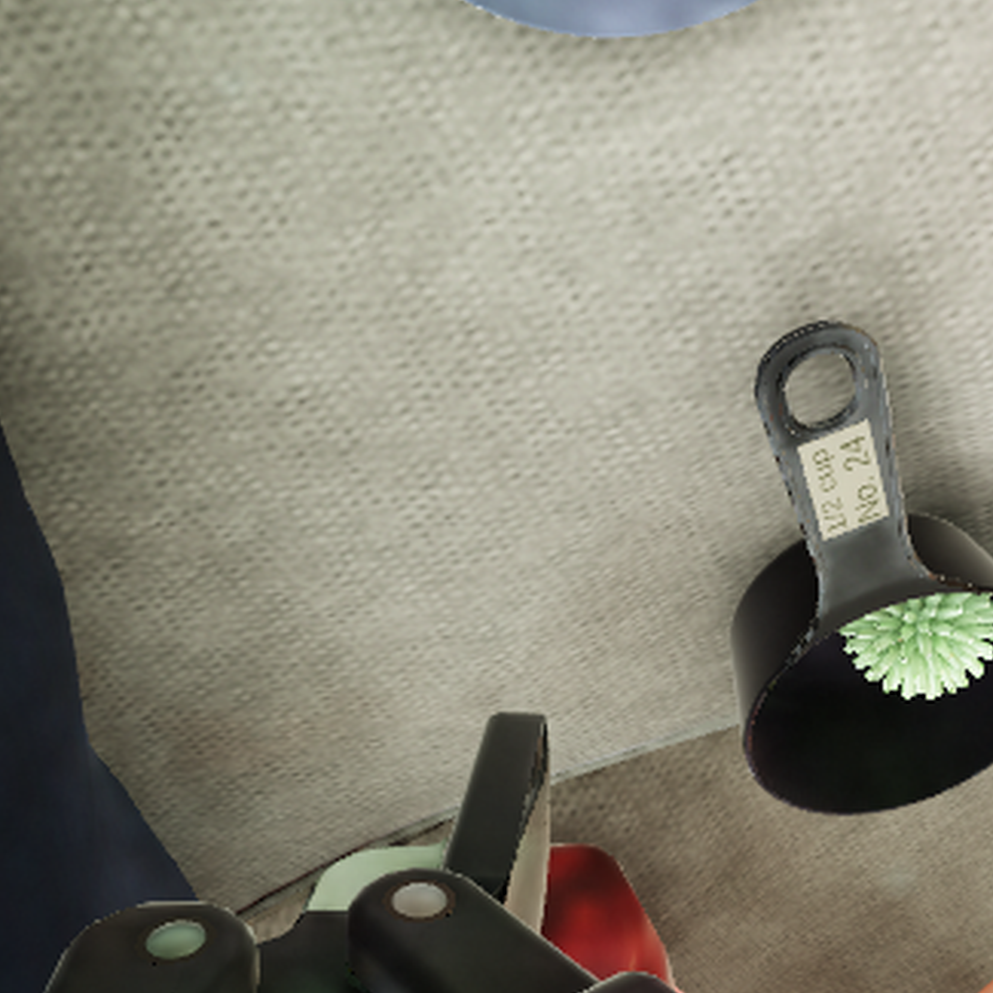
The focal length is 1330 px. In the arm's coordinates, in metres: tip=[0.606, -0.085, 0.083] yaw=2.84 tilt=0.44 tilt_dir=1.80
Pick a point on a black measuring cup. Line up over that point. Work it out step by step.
Black measuring cup: at (896, 762)
Going straight down, the gripper lands at: (661, 272)
Offset right in the picture ≈ 0.071 m
Offset up in the picture ≈ -0.155 m
Picture right, in the arm's axes = (cos(yaw), sin(yaw)) = (cos(2.84), sin(2.84)) = (-0.955, 0.297)
Picture up, in the arm's axes = (-sin(yaw), cos(yaw)) = (-0.297, -0.955)
Move = offset right × picture right + offset up × picture up = 0.071 × (-0.955, 0.297) + (-0.155) × (-0.297, -0.955) = (-0.022, 0.169) m
Target = tip + move = (0.606, -0.085) + (-0.022, 0.169) = (0.584, 0.084) m
Distance to move = √((-0.022)² + 0.169²) = 0.170 m
Already lined up (within 0.02 m)? 0.170 ≥ 0.02, so no
